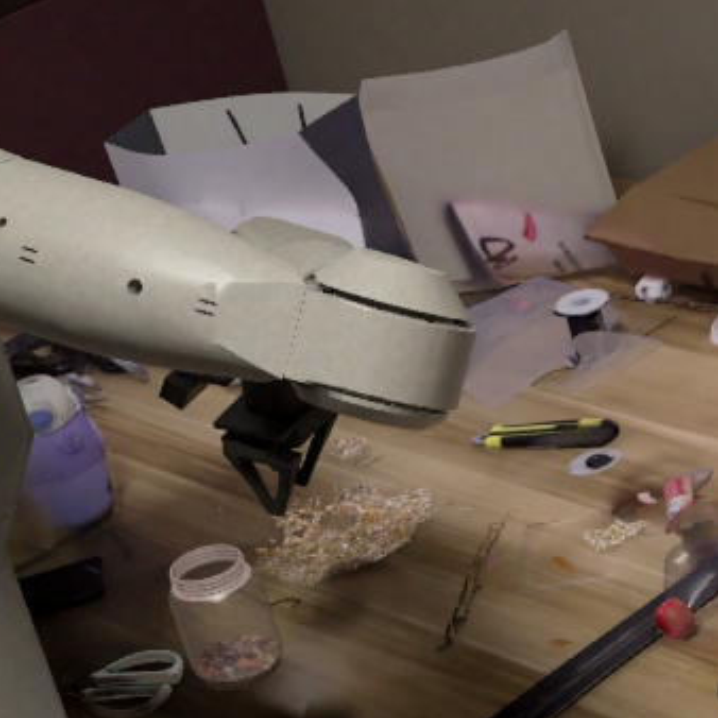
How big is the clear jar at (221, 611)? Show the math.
Physical size ≈ 13.1 cm
Edge pixels: (199, 548), (248, 686)
Size in the image = sqrt((248 - 199)^2 + (686 - 548)^2) = 146 px
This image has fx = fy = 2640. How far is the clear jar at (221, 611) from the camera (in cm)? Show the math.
Distance from the camera = focal length * physical size / size in the image = 2640 * 13.1 / 146 = 236.9 cm
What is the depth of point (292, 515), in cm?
263.5
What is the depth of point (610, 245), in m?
2.861
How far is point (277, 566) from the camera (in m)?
2.553
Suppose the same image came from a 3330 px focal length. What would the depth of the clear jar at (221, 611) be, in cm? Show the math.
Distance from the camera = focal length * physical size / size in the image = 3330 * 13.1 / 146 = 298.8 cm
